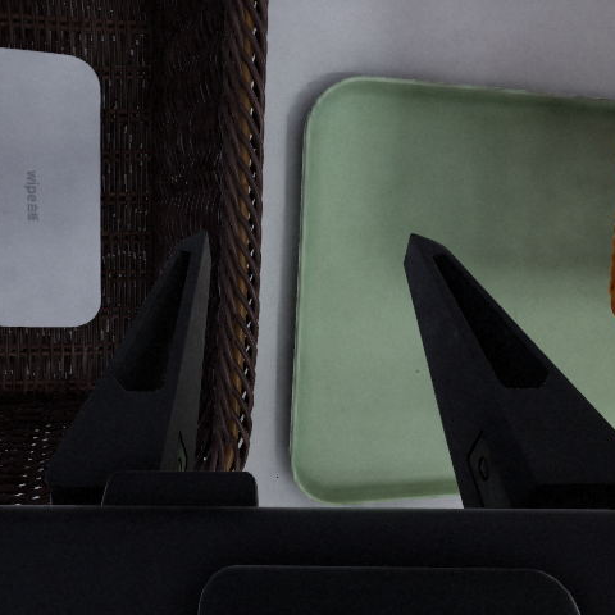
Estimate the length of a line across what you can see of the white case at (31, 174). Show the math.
Physical span ≈ 12.9 cm
Edges: (31, 51), (31, 326)
Span in pixels = 326 - 51 = 275 px
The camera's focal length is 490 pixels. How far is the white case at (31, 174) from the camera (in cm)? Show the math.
Depth = focal length * physical span / span in pixels = 490 * 12.9 / 275 = 23.0 cm
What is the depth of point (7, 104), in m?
0.223
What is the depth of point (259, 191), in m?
0.194
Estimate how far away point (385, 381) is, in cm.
32.3
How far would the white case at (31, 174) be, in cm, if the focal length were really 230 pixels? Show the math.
Depth = focal length * physical span / span in pixels = 230 * 12.9 / 275 = 10.8 cm
